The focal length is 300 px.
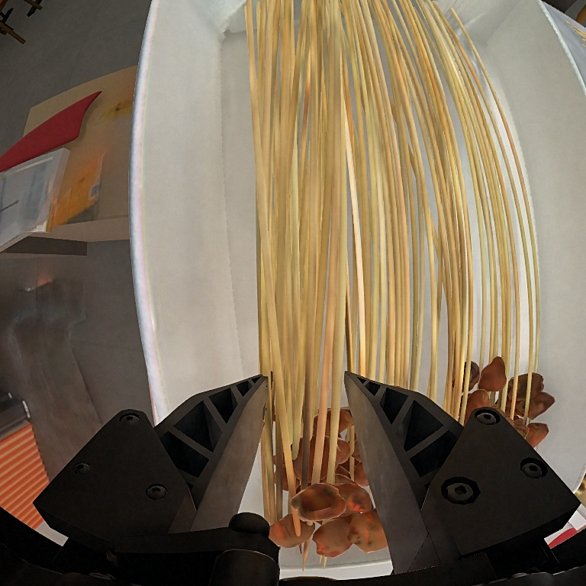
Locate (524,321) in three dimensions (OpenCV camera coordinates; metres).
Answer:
(0.161, 0.020, 0.160)

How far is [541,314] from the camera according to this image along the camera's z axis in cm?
15.6

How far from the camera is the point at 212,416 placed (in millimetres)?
66

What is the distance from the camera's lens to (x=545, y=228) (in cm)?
14.5

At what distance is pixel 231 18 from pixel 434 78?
14.3 centimetres

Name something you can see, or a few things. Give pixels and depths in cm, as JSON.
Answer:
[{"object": "meat skewers", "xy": [458, 305], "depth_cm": 13.8}]

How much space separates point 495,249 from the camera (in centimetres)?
15.8

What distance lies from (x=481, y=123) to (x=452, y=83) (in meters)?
0.031

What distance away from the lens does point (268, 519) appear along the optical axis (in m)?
0.119

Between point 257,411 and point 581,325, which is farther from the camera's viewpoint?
point 581,325

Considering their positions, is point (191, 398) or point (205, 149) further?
point (205, 149)

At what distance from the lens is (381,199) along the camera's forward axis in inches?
5.27

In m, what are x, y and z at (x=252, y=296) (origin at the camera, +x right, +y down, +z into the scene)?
(-0.023, 0.002, 0.168)

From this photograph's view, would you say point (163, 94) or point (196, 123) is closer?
point (163, 94)

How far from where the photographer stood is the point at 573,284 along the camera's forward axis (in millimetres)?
128

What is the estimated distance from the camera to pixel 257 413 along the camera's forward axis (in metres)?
0.085

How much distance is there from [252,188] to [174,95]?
70 millimetres

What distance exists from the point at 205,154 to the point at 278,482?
0.549ft
